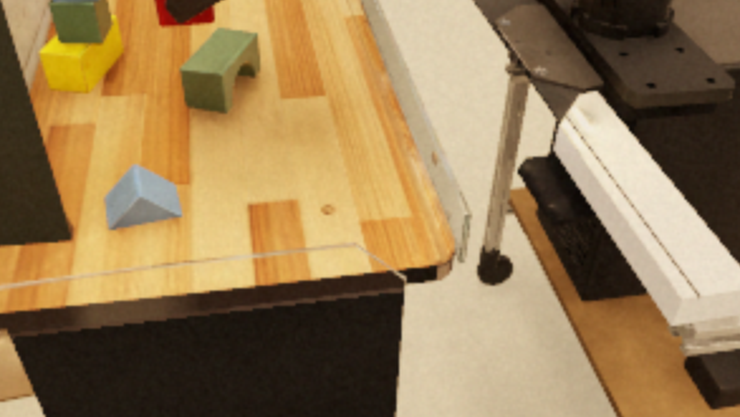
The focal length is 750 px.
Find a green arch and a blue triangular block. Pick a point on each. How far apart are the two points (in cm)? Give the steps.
Green arch: pixel (223, 46), depth: about 49.6 cm
Blue triangular block: pixel (150, 193), depth: about 40.2 cm
Gap in the image plane: about 10.2 cm
Depth gap = 49.6 - 40.2 = 9.4 cm
Total distance = sqrt(gap in the image plane^2 + depth gap^2) = sqrt(10.2^2 + 9.4^2) = 13.9 cm
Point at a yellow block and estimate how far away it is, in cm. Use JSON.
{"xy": [66, 72], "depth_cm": 49.6}
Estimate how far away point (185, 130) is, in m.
0.48
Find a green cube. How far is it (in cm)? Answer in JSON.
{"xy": [74, 13], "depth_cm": 48.4}
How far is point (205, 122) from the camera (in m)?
0.48
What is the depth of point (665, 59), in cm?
48.9
